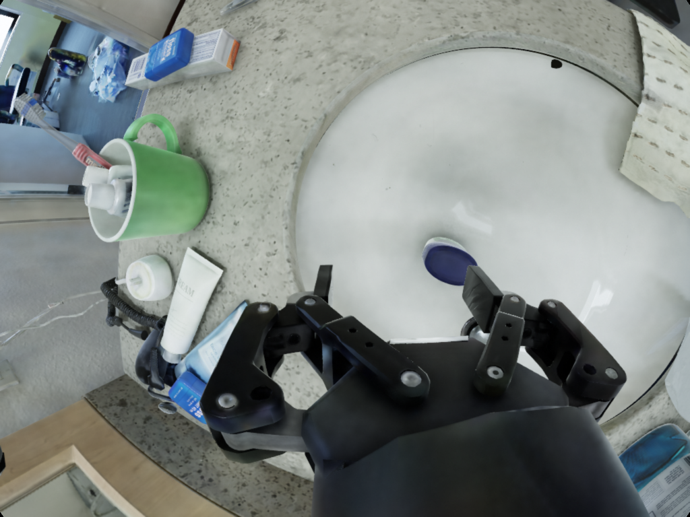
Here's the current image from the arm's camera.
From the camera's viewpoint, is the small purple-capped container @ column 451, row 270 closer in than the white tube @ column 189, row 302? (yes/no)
no

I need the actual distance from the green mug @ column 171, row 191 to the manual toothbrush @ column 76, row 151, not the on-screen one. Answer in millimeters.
89 millimeters

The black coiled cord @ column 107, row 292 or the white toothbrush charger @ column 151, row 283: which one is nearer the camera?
the white toothbrush charger

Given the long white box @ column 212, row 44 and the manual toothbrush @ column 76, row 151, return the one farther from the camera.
the long white box

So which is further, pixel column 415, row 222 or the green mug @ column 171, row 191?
pixel column 415, row 222

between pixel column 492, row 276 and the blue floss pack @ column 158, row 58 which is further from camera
pixel column 492, row 276

